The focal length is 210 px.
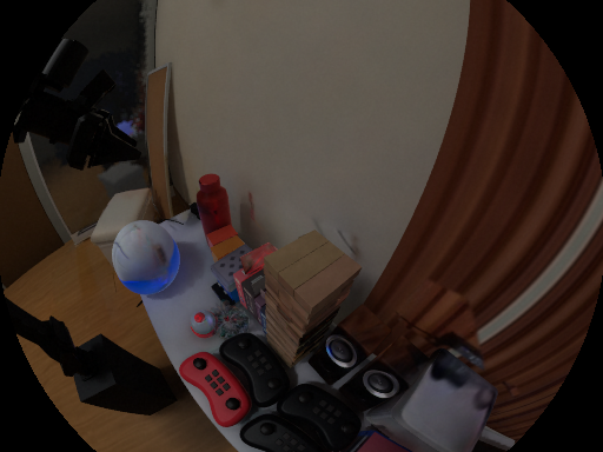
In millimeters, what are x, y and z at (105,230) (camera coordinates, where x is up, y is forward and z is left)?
(-20, 693, 933)

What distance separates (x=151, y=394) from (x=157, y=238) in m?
0.447

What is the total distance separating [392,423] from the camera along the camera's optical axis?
188 mm

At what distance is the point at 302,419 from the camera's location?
244 millimetres

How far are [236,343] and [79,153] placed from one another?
15.11 inches

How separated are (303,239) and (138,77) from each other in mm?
1368

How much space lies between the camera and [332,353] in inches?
11.92

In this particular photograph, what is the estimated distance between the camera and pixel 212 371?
28.7 centimetres

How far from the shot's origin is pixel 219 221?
0.482 m

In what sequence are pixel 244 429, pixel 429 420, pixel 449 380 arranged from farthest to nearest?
1. pixel 244 429
2. pixel 449 380
3. pixel 429 420

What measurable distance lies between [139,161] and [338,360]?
1469mm

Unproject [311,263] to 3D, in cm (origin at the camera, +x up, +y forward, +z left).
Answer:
(-3.9, 21.6, -1.0)

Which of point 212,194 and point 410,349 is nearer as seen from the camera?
point 410,349

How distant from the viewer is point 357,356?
264mm

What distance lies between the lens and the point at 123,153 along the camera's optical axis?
188mm

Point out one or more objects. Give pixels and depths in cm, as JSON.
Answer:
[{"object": "black controller", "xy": [253, 350], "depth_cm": 33.3}, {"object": "red game controller", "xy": [222, 403], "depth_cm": 24.7}, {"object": "wooden block", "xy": [292, 256], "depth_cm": 22.1}, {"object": "off-white box", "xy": [105, 230], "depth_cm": 69.3}]

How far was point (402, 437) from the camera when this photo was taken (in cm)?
18.3

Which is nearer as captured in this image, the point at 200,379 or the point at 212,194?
the point at 200,379
